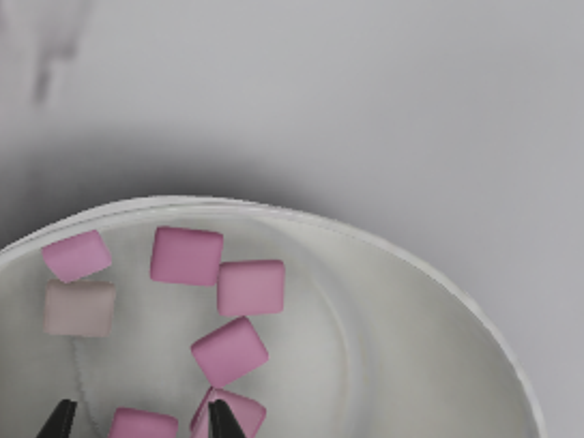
Could you tell me how far apart the point at (503, 215) and the pale candy @ (91, 305) really are (cm)?
Approx. 9.5 cm
Quick one: depth of the pale candy @ (91, 305) (cm)?
Approx. 14.4 cm
distance from camera to the point at (503, 215) (cm)?
Approx. 17.3 cm
how far away is the point at (361, 340) from the camera in this shot
(Unit: cm)
Approx. 16.7 cm
Check: the point at (190, 138) nearer than 30 cm to camera?
Yes
Measure the straight-line distance from the point at (190, 138) to the point at (361, 340). (Unit: cm)
Approx. 5.9 cm
Between the point at (89, 80) and the point at (254, 417), how far is it (cm)?
Approx. 7.8 cm
